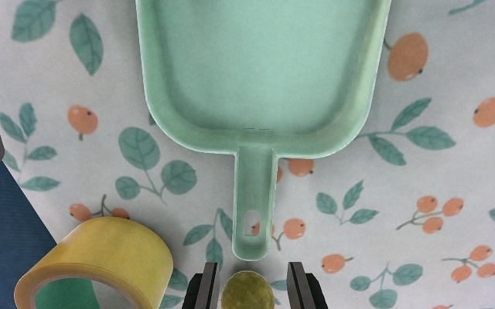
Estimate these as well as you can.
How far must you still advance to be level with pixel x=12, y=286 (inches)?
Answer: 2.7 inches.
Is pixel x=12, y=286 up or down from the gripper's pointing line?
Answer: Down.
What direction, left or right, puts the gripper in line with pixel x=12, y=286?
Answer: Left.
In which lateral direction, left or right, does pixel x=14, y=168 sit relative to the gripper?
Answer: Left.
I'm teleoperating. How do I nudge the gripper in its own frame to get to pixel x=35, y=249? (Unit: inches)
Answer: 8.2 inches to the left / 2.0 inches down / 2.8 inches forward.
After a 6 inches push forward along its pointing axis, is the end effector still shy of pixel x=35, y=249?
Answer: No.
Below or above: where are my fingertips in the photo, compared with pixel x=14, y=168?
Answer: Below.
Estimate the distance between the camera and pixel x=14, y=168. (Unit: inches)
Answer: 6.5 inches.
